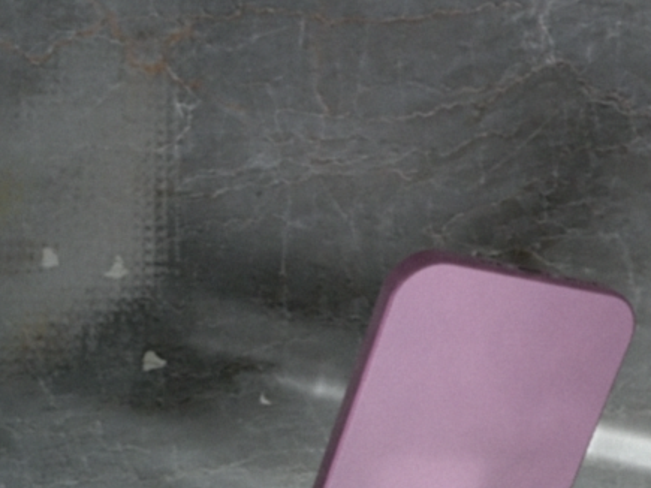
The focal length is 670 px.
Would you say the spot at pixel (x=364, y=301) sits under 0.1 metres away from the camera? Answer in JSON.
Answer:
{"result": false}
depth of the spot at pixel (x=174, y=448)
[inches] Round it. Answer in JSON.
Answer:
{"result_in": 13}
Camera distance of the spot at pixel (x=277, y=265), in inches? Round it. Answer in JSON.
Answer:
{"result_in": 11}
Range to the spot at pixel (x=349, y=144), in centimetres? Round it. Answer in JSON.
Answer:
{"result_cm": 26}
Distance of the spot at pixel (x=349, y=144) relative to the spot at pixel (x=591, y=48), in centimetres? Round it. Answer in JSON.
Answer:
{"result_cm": 10}
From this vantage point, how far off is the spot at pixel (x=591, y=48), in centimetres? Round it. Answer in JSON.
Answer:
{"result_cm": 22}
